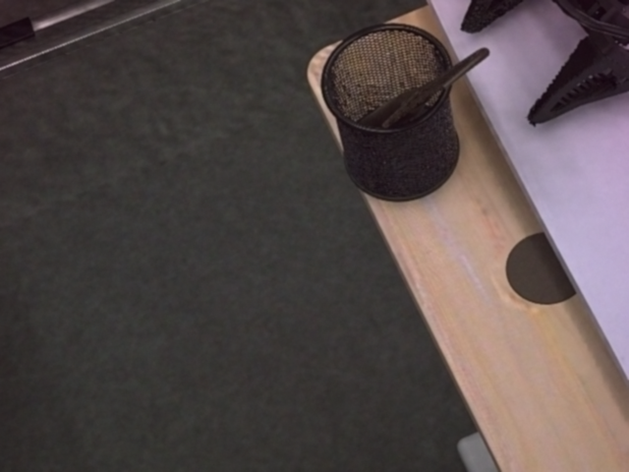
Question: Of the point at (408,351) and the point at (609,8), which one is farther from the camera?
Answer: The point at (408,351).

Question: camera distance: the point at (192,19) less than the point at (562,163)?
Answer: No.

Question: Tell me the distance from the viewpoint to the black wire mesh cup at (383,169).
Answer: 131 centimetres.

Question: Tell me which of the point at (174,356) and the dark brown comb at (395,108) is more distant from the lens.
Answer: The point at (174,356).

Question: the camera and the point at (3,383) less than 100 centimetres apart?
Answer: No.

